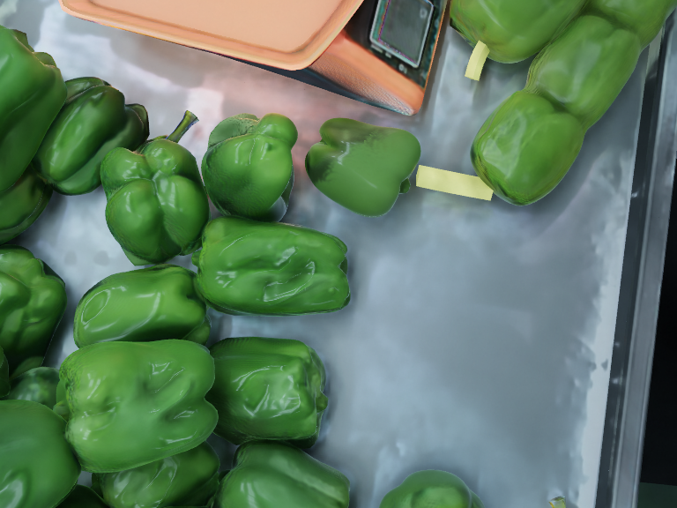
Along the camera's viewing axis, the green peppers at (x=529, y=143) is 55.9 centimeters out.
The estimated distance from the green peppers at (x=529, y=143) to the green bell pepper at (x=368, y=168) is 12.5 centimeters.
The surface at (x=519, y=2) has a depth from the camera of 58.4 centimeters.
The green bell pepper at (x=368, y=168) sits 54.6 centimeters from the camera.
